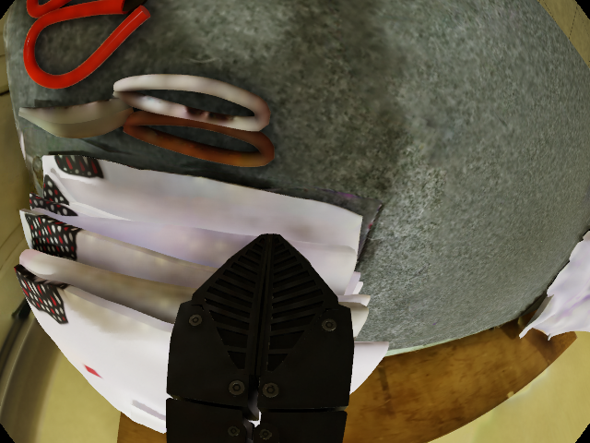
The red handled scissors at (x=140, y=16) lies at a distance from the folded shirt at (x=127, y=366) of about 0.204 metres.
Measured from the camera, the farther of the folded shirt at (x=127, y=366) and the red handled scissors at (x=140, y=16) is the folded shirt.
Of the pair pixel (x=166, y=180) and pixel (x=265, y=250), the one farther out is pixel (x=166, y=180).
The distance between the lens and pixel (x=35, y=234) is 0.102 metres.
Pixel (x=191, y=329) is at a depth of 0.070 metres.
Measured from the camera, the closer of pixel (x=140, y=298) and pixel (x=88, y=173) is pixel (x=140, y=298).
